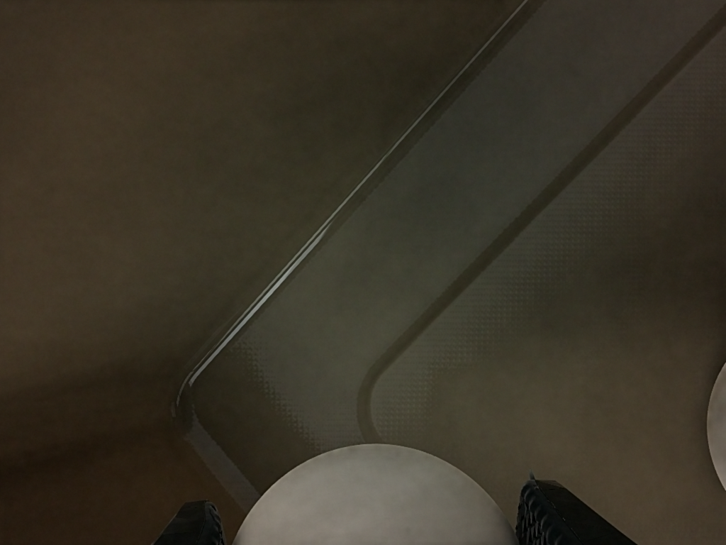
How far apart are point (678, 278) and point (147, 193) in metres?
0.096

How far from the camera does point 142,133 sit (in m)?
0.129

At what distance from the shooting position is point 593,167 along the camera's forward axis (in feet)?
0.523

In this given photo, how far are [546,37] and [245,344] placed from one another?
9.0cm

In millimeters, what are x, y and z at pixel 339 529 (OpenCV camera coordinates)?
(-3, 28, 94)

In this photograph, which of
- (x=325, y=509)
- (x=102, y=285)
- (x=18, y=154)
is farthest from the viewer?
(x=102, y=285)

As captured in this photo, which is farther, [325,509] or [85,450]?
[85,450]

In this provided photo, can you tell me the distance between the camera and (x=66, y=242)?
13.7 centimetres

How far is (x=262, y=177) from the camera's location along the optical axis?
0.512ft

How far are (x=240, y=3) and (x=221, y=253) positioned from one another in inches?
2.23

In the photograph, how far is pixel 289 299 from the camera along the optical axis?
0.598 feet

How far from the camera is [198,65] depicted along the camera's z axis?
127 mm

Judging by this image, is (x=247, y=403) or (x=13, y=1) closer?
(x=13, y=1)

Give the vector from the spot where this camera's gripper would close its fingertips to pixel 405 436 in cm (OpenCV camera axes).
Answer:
(0.8, -0.5, 5.6)

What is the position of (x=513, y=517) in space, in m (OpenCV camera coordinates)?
(0.030, 0.048, 0.166)

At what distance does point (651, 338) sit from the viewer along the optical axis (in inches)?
6.17

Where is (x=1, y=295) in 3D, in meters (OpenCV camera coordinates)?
(-0.058, 0.004, 0.136)

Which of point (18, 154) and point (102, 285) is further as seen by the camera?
point (102, 285)

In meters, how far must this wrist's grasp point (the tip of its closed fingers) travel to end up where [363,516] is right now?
0.025

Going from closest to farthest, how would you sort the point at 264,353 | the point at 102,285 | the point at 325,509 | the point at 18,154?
the point at 325,509, the point at 18,154, the point at 102,285, the point at 264,353

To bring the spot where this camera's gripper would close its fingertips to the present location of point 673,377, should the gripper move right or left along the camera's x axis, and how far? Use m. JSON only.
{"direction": "right", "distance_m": 0.056}

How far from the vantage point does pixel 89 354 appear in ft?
0.536

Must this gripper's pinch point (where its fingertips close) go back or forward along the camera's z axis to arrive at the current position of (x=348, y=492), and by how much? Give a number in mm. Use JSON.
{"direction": "back", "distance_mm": 20}

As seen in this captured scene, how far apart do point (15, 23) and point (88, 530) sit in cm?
9.7

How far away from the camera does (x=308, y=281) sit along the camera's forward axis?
18.1 cm

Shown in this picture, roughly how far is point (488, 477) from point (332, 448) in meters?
0.034

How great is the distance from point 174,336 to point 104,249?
3.9 cm
